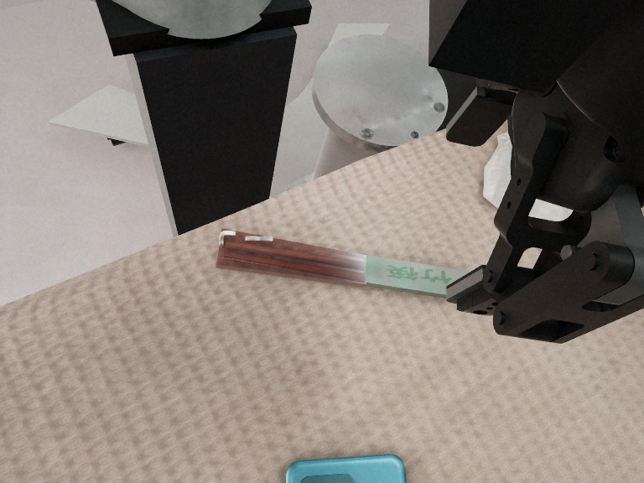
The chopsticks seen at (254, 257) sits 13 inches from the camera.
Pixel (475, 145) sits 10 inches from the camera.
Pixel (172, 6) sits 14 inches from the camera.
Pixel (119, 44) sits 15 inches from the camera.
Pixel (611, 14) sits 3 inches from the camera.
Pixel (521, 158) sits 6 inches from the camera.
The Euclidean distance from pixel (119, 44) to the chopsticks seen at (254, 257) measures 8 inches.
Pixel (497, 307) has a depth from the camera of 7 inches.
